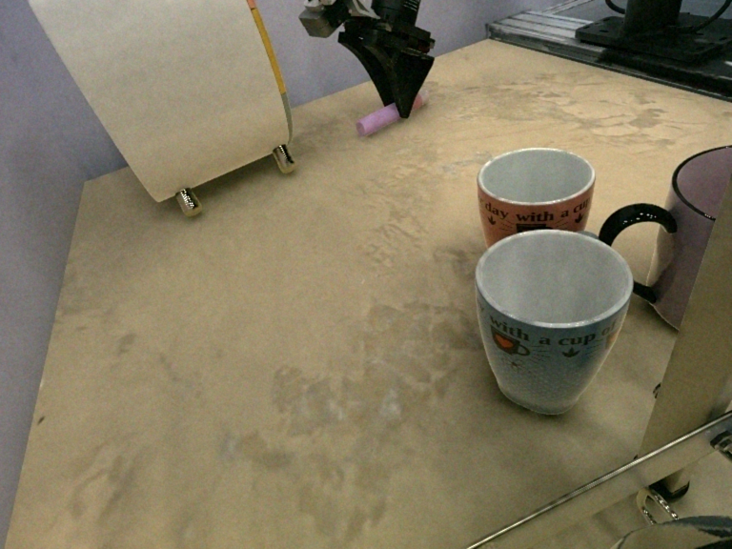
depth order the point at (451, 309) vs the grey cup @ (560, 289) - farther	The point at (451, 309).
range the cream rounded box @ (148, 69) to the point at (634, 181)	44.4 centimeters.
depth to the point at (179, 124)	42.9 centimeters.
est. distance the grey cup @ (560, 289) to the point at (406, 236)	17.3 centimeters.
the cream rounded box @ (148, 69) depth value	39.4 centimeters.
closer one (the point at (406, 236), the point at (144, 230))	The point at (406, 236).
